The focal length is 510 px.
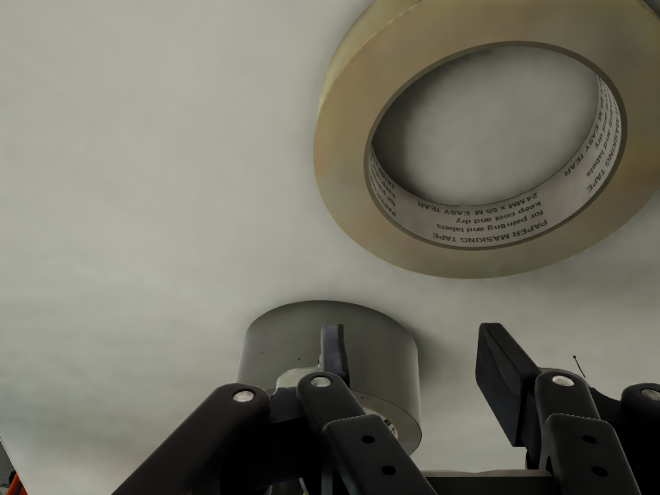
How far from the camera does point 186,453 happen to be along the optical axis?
9.6 cm

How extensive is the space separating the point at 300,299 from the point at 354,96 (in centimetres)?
13.5

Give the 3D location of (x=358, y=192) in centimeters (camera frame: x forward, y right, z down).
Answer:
(17.8, 1.0, -1.9)

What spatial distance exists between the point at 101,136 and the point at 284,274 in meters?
0.10

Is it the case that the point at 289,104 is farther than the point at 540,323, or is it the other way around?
the point at 540,323

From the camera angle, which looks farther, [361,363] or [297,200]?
[361,363]

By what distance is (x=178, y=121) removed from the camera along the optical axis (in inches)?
7.50

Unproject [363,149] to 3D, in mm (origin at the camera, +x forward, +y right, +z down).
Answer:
(165, 11, -32)

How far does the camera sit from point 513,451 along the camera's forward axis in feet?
1.24

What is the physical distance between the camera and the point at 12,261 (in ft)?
0.84

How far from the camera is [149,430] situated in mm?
397

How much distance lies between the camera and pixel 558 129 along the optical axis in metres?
0.18

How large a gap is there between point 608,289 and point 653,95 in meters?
0.12

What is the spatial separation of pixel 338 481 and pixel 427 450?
319 mm

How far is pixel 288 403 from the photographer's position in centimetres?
12.3

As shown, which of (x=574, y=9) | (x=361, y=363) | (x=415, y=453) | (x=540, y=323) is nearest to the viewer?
(x=574, y=9)

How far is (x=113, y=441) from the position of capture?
1.370 ft
